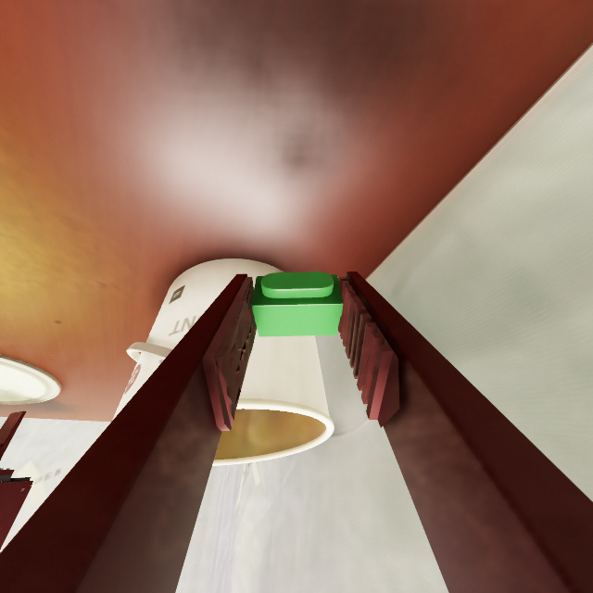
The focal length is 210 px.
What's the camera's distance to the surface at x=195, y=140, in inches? 5.8 inches.
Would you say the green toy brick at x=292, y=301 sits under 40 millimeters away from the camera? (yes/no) No.
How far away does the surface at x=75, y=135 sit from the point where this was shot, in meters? 0.139 meters.
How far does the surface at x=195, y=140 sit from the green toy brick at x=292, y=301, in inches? 5.8 inches.
